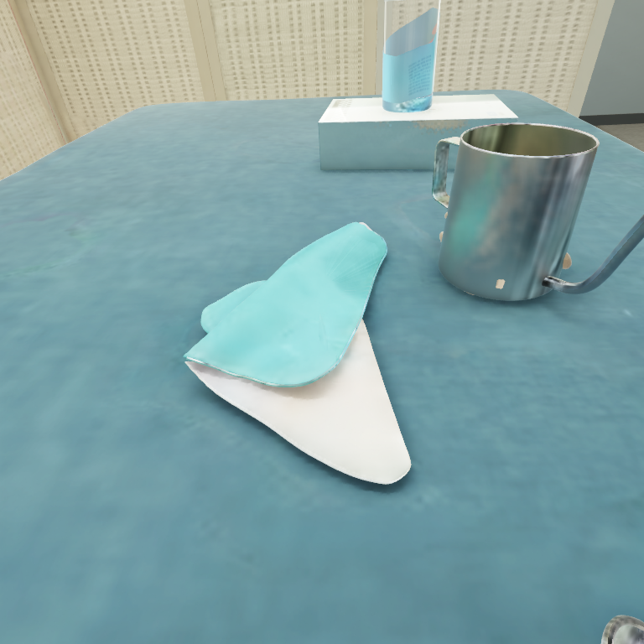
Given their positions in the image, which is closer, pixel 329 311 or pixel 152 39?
pixel 329 311

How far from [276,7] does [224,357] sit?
108.8 cm

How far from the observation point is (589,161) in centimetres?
18.8

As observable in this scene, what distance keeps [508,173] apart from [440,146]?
0.080 m

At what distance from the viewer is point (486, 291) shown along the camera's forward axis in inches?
8.89

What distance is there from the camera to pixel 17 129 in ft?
3.096

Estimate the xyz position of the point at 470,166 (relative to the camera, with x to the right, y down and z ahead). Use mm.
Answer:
(74, -77, 202)

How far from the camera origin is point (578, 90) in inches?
38.80

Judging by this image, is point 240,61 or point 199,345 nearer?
point 199,345

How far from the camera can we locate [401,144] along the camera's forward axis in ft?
1.300

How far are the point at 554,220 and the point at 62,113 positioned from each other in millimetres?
1403

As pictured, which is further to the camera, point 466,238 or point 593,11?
point 593,11

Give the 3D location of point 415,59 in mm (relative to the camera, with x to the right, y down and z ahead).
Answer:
(86, -242, 376)

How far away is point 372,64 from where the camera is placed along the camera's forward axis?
994mm

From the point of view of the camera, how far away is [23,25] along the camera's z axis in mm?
1057

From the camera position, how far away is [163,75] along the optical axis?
1.073 meters

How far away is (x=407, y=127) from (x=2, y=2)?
1.196 m
